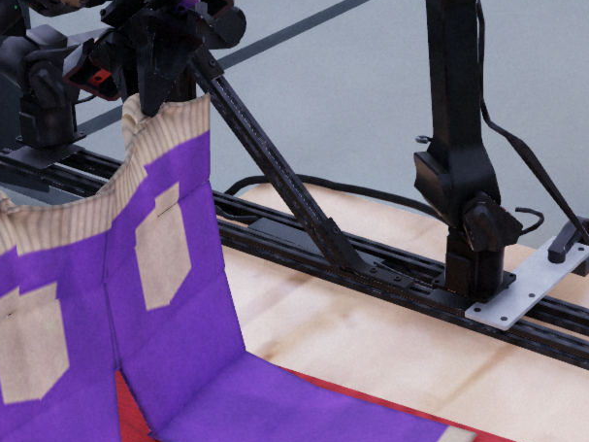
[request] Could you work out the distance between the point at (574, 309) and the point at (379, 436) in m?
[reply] 0.37 meters.
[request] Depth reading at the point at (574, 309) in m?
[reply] 1.45 meters.
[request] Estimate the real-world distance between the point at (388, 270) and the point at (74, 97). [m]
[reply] 0.47 meters.
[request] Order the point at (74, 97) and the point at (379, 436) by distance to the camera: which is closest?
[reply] The point at (379, 436).
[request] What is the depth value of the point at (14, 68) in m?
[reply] 1.72 meters.
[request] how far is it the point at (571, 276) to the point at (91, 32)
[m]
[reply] 0.67 meters.
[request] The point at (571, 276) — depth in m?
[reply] 1.55 meters.
